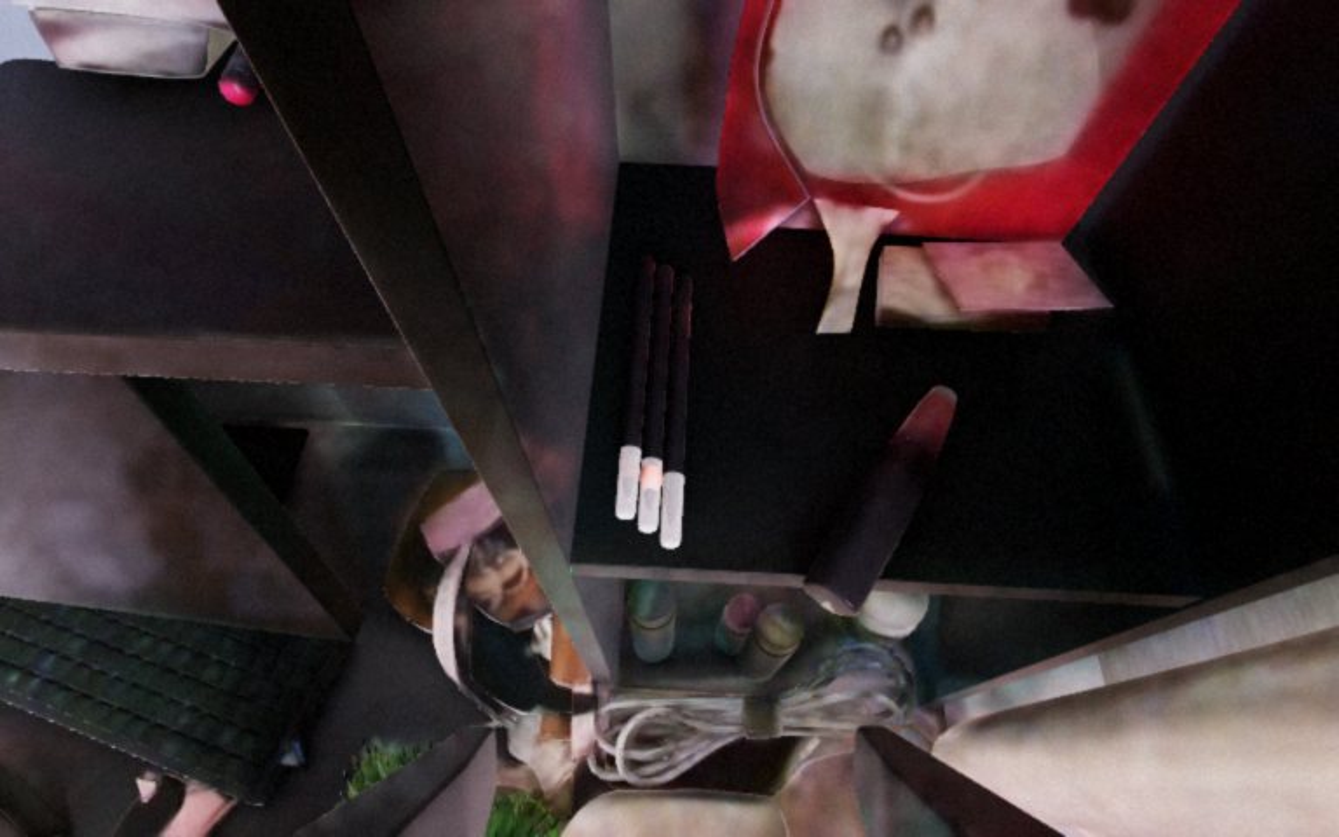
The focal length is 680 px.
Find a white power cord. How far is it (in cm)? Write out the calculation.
Location: (748, 714)
Edge pixels: (591, 770), (915, 691)
Size in the image = √((915 − 591)² + (770 − 691)²) = 333 px
Actual size ≈ 24.9 cm
Distance from the camera = focal length × actual size / size in the image = 680 × 24.9 / 333 = 50.8 cm
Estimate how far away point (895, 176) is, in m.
0.313
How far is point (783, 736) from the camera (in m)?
0.514
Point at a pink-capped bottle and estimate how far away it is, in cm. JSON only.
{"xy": [727, 632], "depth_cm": 51.3}
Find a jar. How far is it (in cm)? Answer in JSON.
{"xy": [755, 656], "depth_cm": 49.0}
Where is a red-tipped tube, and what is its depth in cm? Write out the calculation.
Location: (865, 529)
Edge pixels: (824, 607), (918, 443)
Size in the image = √((918 − 824)² + (607 − 443)²) = 189 px
Actual size ≈ 7.6 cm
Distance from the camera = focal length × actual size / size in the image = 680 × 7.6 / 189 = 27.3 cm
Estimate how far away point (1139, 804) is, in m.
0.244
